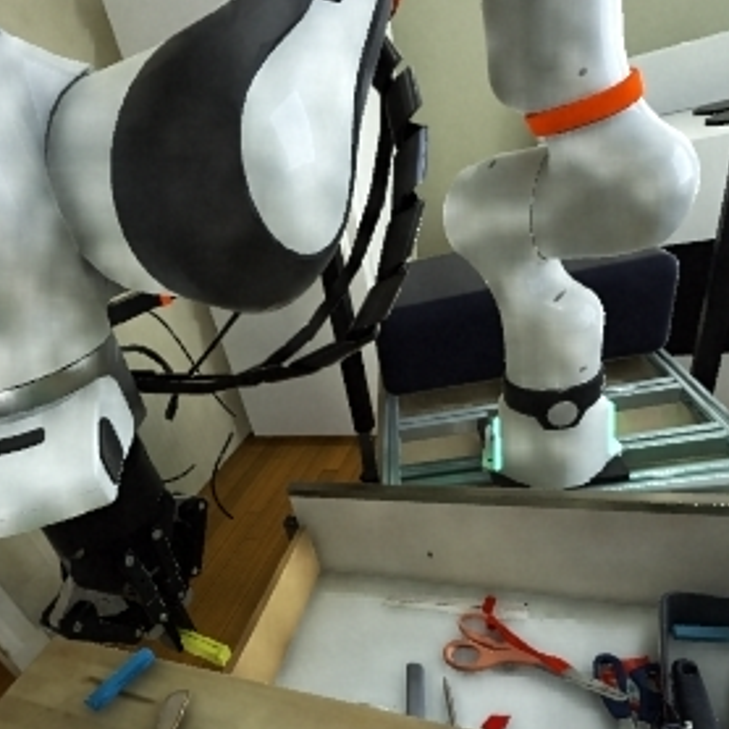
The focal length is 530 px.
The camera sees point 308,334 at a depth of 31.0 centimeters.
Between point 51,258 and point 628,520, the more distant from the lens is point 628,520.
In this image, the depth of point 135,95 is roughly 20.8 centimeters.
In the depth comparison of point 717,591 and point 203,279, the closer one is point 203,279.
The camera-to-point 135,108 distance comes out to 20.5 centimeters.
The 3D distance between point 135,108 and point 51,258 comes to 7.2 centimeters.
